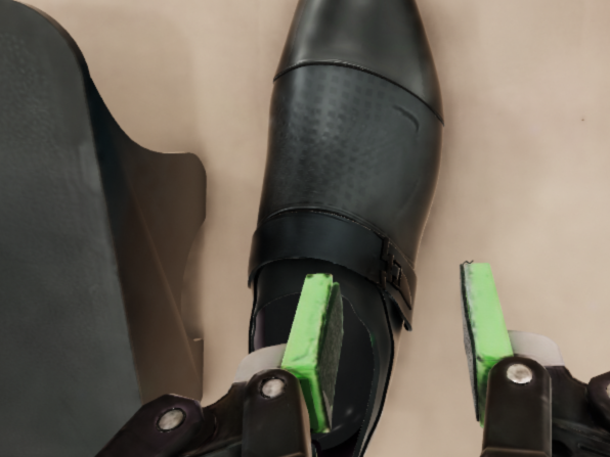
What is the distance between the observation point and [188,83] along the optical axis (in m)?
0.313

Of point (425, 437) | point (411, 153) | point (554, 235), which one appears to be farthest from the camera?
point (425, 437)

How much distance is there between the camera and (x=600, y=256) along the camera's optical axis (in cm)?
29.8

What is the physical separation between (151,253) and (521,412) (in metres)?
0.207

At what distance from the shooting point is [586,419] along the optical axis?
0.322ft

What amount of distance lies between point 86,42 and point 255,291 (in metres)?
0.179

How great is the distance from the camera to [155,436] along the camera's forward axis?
0.113 m

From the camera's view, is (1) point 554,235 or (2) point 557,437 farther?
(1) point 554,235

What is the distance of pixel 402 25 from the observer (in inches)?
9.91

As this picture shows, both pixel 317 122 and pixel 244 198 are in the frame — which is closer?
pixel 317 122

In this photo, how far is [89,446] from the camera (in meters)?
0.307

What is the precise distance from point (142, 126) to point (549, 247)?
248 mm

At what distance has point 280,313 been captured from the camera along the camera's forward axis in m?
0.293

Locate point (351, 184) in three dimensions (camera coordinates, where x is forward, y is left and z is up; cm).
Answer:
(24.8, -2.2, 2.1)

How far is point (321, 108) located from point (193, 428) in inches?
6.83

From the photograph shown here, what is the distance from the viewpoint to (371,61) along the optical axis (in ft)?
0.832

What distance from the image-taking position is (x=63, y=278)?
250 millimetres

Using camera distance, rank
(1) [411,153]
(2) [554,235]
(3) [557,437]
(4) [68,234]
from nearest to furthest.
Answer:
1. (3) [557,437]
2. (4) [68,234]
3. (1) [411,153]
4. (2) [554,235]

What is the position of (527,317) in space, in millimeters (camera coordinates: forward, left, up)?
(317, -137, -55)

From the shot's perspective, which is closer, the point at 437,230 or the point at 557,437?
the point at 557,437

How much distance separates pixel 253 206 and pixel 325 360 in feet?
0.675

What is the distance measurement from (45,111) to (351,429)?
21.6 centimetres

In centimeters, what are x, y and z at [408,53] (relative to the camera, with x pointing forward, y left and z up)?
(25.5, -5.1, 8.6)
